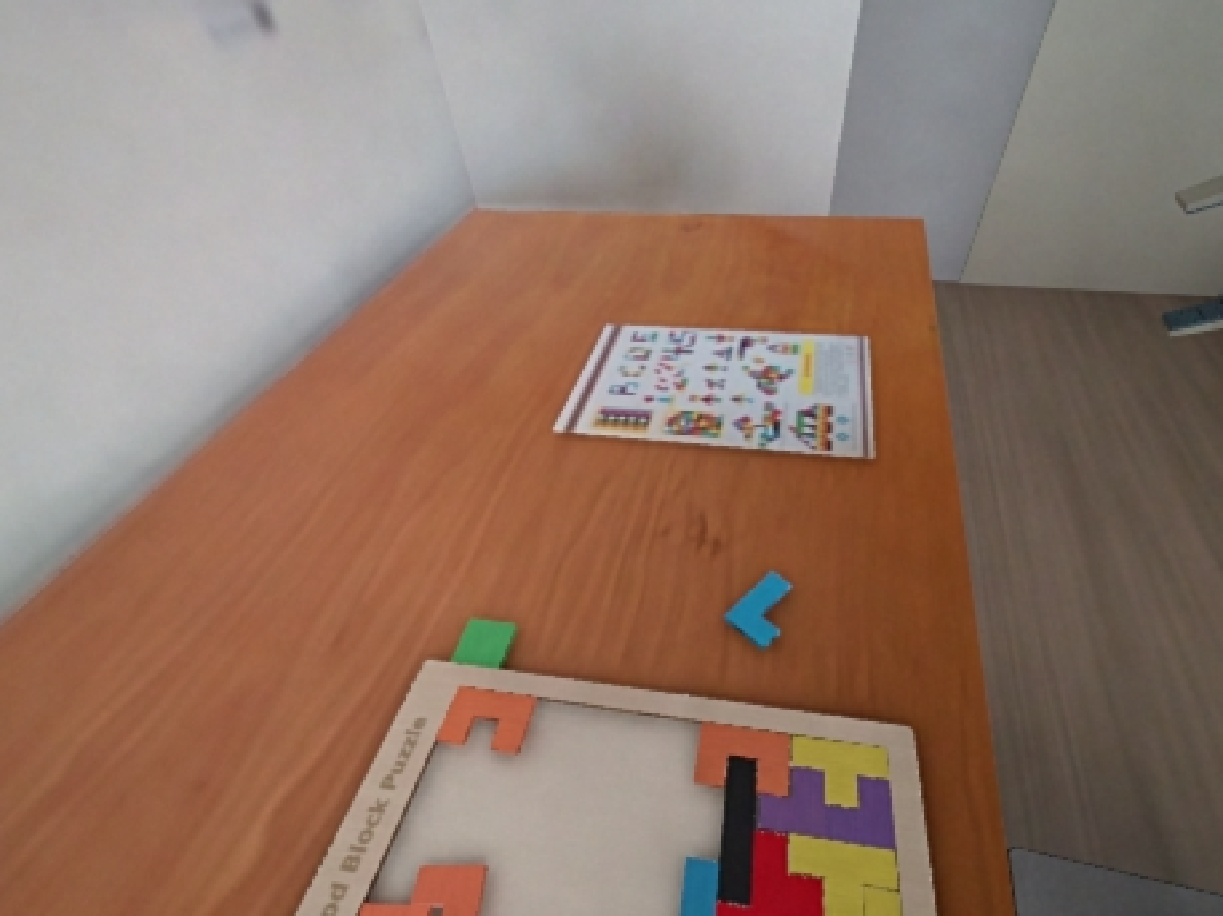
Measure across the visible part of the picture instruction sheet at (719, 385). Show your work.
True span ~ 24.9 cm
Edges: (582, 374), (870, 398)
Span in the image = sqrt((870 - 582)**2 + (398 - 374)**2) = 289 px
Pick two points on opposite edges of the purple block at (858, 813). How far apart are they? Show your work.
True span ~ 2.9 cm
Edges: (825, 813), (891, 813)
Span in the image = 891 - 825 = 66 px
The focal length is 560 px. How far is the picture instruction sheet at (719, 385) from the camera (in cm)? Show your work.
Depth = focal length * true span / span in the image = 560 * 24.9 / 289 = 48.2 cm
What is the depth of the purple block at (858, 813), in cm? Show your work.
Depth = focal length * true span / span in the image = 560 * 2.9 / 66 = 24.6 cm
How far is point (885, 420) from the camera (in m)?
0.45
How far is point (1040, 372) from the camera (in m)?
1.67
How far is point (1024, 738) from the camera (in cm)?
98.4
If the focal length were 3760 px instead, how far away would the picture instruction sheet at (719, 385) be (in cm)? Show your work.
Depth = focal length * true span / span in the image = 3760 * 24.9 / 289 = 324.0 cm
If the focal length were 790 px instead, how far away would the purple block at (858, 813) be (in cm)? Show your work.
Depth = focal length * true span / span in the image = 790 * 2.9 / 66 = 34.7 cm
